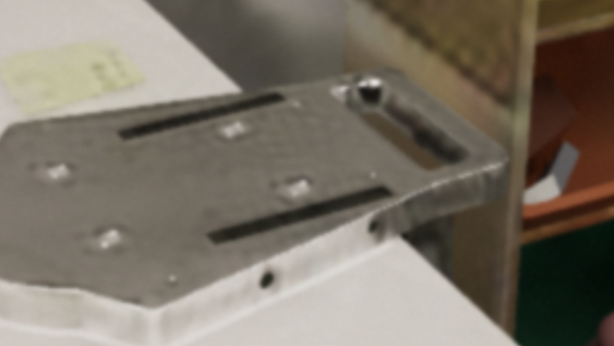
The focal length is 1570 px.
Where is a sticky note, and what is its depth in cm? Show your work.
Pixel: (99, 63)
Endpoints: (7, 87), (131, 62)
Span in pixels = sqrt((131 - 7)**2 + (87 - 62)**2) = 126 px
True span ~ 7.6 cm
Depth = focal length * true span / span in pixels = 1570 * 7.6 / 126 = 94.7 cm
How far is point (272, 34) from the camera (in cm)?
166.5
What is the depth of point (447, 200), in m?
0.77
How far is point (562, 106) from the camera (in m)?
1.46
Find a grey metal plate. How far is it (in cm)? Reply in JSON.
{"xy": [89, 224], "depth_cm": 73.4}
